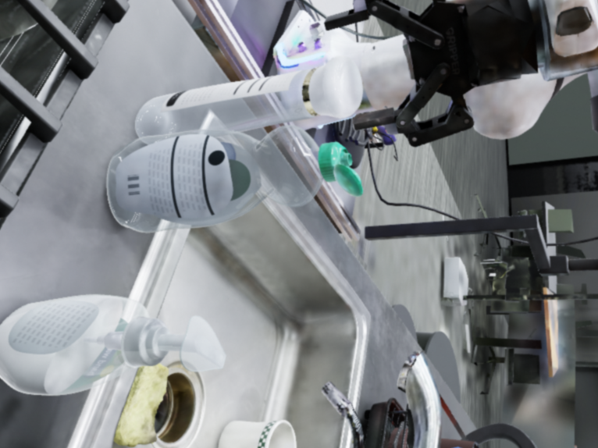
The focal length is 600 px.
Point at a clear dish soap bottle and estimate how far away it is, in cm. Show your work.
Location: (202, 171)
Endpoints: (208, 129), (220, 223)
Span in the image = √((220 - 208)² + (223 - 129)²) = 95 px
Actual span ≈ 7.9 cm
Distance from the camera = focal length × actual span / span in the image = 600 × 7.9 / 95 = 49.9 cm
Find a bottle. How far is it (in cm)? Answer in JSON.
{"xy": [211, 109], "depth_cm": 53.3}
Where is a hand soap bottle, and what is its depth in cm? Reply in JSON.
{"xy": [121, 336], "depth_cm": 37.9}
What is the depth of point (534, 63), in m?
0.468
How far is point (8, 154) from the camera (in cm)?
36.9
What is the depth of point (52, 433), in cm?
46.3
